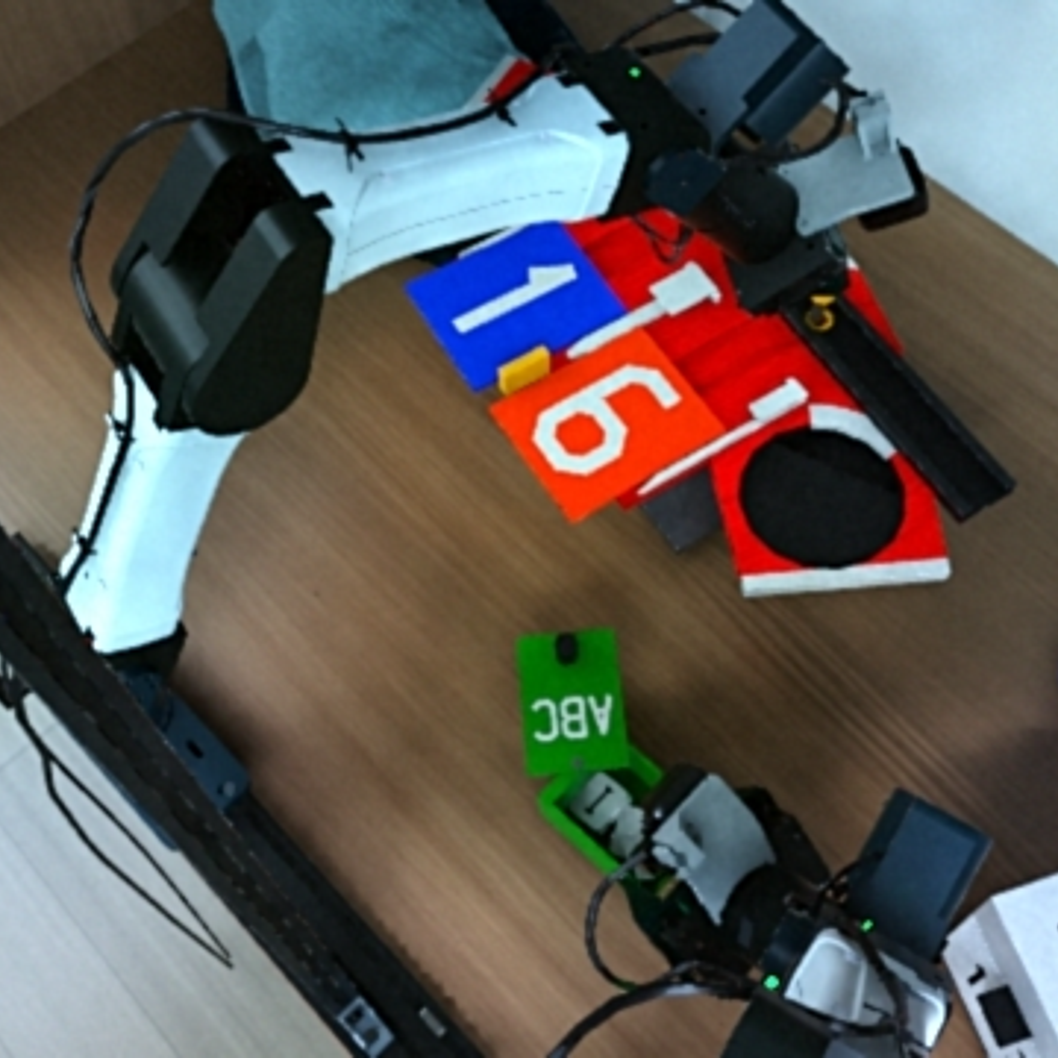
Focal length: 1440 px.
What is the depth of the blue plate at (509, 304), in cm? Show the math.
Real size ≈ 12.5 cm
Edge pixels: (438, 340), (590, 263)
Apparent size = √((590 − 438)² + (340 − 263)²) = 170 px
Distance from the camera = focal length × real size / apparent size = 1440 × 12.5 / 170 = 105.9 cm
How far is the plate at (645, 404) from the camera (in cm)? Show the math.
Real size ≈ 12.6 cm
Edge pixels: (529, 466), (684, 377)
Apparent size = √((684 − 529)² + (466 − 377)²) = 179 px
Distance from the camera = focal length × real size / apparent size = 1440 × 12.6 / 179 = 101.4 cm
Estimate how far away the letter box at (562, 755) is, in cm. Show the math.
Real size ≈ 6.8 cm
Edge pixels: (526, 769), (625, 734)
Apparent size = √((625 − 526)² + (769 − 734)²) = 105 px
Distance from the camera = focal length × real size / apparent size = 1440 × 6.8 / 105 = 93.3 cm
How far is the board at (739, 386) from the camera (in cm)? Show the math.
Real size ≈ 33.1 cm
Edge pixels: (588, 260), (945, 558)
Apparent size = √((945 − 588)² + (558 − 260)²) = 465 px
Distance from the camera = focal length × real size / apparent size = 1440 × 33.1 / 465 = 102.5 cm
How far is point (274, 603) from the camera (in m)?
1.055
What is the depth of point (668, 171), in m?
0.749
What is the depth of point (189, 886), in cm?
172.0
